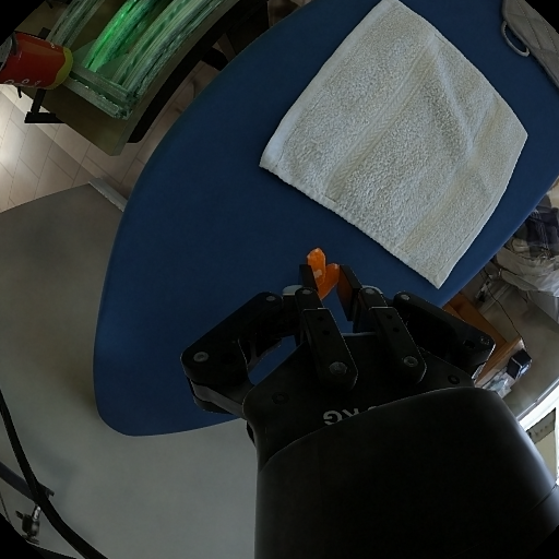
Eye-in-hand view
Where along the depth axis is the white cloth near (455, 144), counting from the camera? The white cloth near (455, 144) sits about 0.174 m away.
how far away is the white cloth near (455, 144) from the spot at pixel (281, 252) Straight line: 0.203 m.
Work out whether the spot at pixel (258, 272) or the spot at pixel (185, 475) is the more distant one. The spot at pixel (185, 475), I'd say.
